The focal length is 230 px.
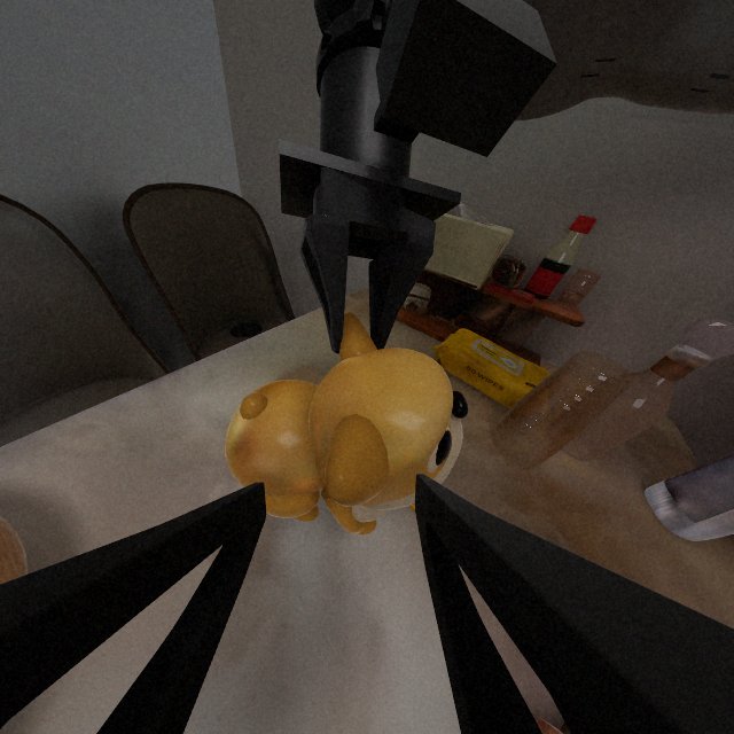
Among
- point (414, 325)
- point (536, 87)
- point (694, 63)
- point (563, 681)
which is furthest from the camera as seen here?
point (414, 325)

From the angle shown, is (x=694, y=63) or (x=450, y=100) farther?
(x=694, y=63)

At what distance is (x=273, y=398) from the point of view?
0.144 m

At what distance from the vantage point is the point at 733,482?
262 millimetres

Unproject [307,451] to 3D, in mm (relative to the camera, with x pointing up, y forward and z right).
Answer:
(-48, 131, -34)

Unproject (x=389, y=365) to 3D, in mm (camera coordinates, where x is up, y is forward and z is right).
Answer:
(1, 131, 13)

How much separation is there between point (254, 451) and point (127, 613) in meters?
0.091

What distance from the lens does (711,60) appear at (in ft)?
0.444

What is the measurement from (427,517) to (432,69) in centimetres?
12.3

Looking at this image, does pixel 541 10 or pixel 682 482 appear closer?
pixel 541 10

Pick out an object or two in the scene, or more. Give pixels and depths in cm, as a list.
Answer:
- small translucent jar [580, 281]: 45.2 cm
- dark sauce bottle [561, 258]: 44.5 cm
- yellow toy dog [360, 460]: 8.7 cm
- tall transparent cup [594, 388]: 25.0 cm

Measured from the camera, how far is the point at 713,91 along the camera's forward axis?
0.150 metres

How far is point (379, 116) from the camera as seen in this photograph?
0.101 m

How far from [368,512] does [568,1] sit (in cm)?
28.4

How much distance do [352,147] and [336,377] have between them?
123mm

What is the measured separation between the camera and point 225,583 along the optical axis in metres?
0.060

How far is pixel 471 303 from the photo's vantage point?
2.008ft

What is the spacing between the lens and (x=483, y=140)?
7.9 cm
